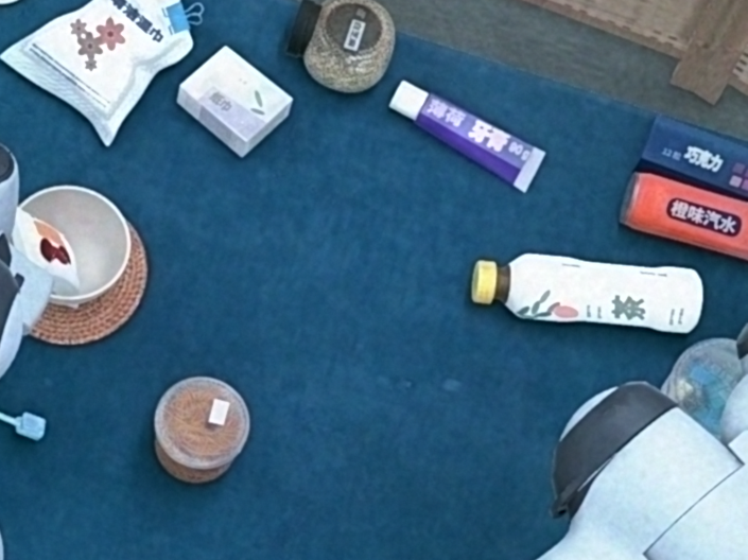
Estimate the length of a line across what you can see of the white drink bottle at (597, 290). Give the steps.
True size ~ 5.7 cm
Edges: (595, 321), (600, 264)
Size in pixels = sqrt((600 - 595)**2 + (321 - 264)**2) = 57 px
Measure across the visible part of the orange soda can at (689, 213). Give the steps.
True size ~ 5.4 cm
Edges: (682, 240), (696, 188)
Size in pixels = sqrt((696 - 682)**2 + (240 - 188)**2) = 54 px
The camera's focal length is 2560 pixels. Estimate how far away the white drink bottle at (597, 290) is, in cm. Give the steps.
Distance = focal length * true size / size in pixels = 2560 * 5.7 / 57 = 256.0 cm
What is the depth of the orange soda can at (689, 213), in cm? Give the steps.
Distance = focal length * true size / size in pixels = 2560 * 5.4 / 54 = 256.0 cm
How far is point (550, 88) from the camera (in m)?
2.676
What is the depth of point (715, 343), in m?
2.509
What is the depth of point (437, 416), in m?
2.515
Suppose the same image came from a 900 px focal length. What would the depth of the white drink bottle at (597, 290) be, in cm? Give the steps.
Distance = focal length * true size / size in pixels = 900 * 5.7 / 57 = 90.0 cm
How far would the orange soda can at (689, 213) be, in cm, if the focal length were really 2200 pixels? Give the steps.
Distance = focal length * true size / size in pixels = 2200 * 5.4 / 54 = 220.0 cm
